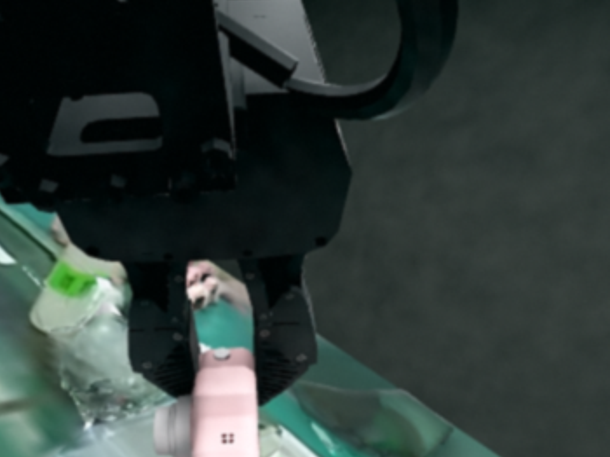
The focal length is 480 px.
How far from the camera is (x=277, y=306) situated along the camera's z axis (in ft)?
0.63

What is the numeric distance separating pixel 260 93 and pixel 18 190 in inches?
2.20

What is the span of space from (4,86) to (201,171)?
31 millimetres

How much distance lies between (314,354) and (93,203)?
0.13 metres

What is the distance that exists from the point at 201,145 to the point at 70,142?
31 millimetres

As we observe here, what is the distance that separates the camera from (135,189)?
8.4 centimetres

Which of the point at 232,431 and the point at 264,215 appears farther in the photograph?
the point at 232,431

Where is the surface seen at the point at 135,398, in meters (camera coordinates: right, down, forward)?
(-0.223, 0.221, 0.582)

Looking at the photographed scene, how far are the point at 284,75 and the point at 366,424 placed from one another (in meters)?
0.74

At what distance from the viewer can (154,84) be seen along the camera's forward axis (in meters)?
0.07

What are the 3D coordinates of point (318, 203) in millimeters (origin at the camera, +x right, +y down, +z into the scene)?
(3, -6, 137)

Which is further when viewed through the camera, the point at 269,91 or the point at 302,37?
the point at 302,37

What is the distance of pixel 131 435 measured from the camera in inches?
21.58

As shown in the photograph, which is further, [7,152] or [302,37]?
[302,37]

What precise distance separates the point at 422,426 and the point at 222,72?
91.4 centimetres

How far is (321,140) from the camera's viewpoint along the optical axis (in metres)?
0.12

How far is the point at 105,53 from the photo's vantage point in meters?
0.07

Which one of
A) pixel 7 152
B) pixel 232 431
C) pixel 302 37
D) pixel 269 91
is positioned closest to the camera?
pixel 7 152

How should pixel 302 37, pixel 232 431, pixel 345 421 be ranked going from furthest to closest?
pixel 345 421 > pixel 232 431 > pixel 302 37

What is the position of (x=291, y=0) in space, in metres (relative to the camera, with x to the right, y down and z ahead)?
(-0.005, -0.065, 0.151)

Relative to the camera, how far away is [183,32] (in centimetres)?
6.8

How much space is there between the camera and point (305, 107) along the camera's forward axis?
0.11m

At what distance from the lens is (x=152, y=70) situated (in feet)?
0.23
